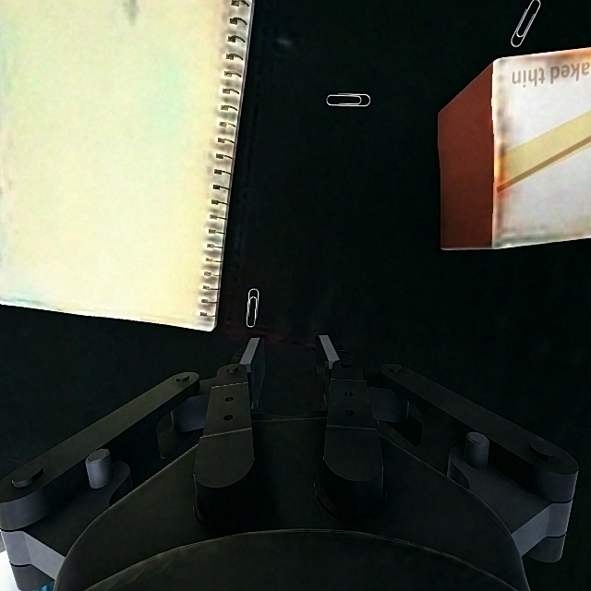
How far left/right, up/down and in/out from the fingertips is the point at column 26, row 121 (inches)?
left 6.2, up 5.3, forward 1.6
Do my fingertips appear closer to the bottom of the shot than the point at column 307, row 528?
no
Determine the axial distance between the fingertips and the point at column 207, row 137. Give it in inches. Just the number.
1.6
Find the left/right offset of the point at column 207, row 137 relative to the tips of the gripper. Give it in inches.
left 2.0
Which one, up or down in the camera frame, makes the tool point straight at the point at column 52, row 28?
up
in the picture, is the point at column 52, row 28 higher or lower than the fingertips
higher
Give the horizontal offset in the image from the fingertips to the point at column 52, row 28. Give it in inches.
left 5.3
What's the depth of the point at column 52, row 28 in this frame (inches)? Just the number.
6.0
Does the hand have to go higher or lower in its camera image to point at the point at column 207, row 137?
up
